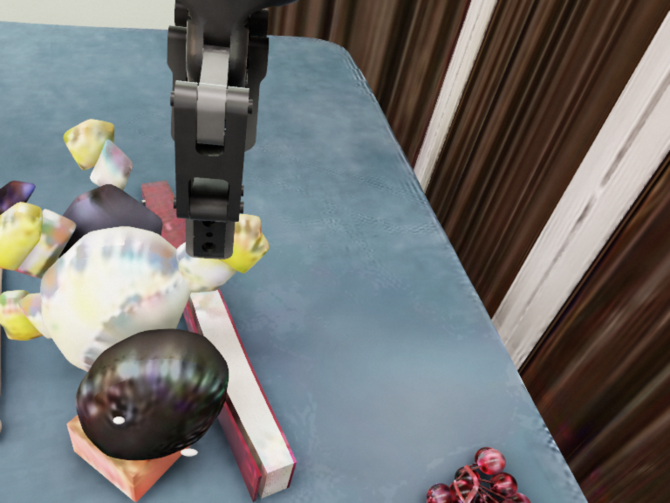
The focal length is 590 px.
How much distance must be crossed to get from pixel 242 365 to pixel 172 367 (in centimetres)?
11.1

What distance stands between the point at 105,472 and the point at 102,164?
19.7 centimetres

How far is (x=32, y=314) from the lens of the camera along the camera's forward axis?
0.361 m

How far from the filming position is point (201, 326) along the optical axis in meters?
0.459

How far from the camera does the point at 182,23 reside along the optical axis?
0.826 ft

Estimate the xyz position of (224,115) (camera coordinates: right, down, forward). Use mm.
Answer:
(-37, -45, 199)

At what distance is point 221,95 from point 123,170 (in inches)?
7.09

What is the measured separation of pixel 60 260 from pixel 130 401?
0.091 meters

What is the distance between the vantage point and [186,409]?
0.334 meters

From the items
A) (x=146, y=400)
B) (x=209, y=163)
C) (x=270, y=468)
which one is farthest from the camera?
(x=270, y=468)

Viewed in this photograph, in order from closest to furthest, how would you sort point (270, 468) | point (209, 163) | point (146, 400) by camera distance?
1. point (209, 163)
2. point (146, 400)
3. point (270, 468)

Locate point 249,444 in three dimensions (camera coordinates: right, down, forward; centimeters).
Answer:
(-5.7, 12.8, 39.5)

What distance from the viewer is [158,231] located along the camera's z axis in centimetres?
36.7

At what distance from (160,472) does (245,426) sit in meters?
0.063

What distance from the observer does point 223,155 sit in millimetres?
210

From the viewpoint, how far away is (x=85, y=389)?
12.97 inches

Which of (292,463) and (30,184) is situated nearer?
(30,184)

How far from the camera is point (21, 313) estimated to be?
365 millimetres

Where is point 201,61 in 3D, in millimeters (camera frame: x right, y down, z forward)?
(-48, -68, 212)

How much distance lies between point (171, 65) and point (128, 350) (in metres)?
0.167

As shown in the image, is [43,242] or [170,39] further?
[43,242]

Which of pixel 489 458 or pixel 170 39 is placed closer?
pixel 170 39

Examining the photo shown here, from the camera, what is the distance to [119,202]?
1.162ft
